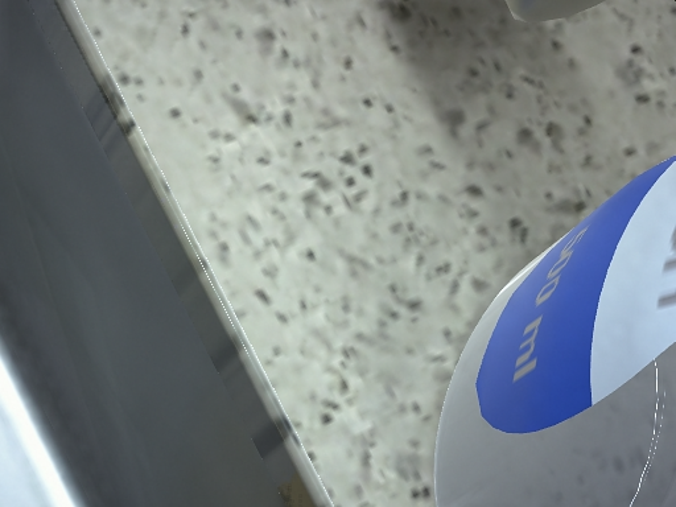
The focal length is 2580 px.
Measured from the camera, pixel [387, 153] sits behind pixel [557, 295] by 3.0 inches.
From the viewpoint of this photo, pixel [236, 394] is 22.3 inches away.
Pixel [264, 379] is at a depth of 21.8 inches.
From the viewpoint of this photo, pixel [170, 196] is 22.1 inches away.
Relative to the camera, pixel [116, 11] sits at a depth of 22.4 inches.
The vector from pixel [149, 221] to pixel [264, 379] has a length of 1.8 inches.
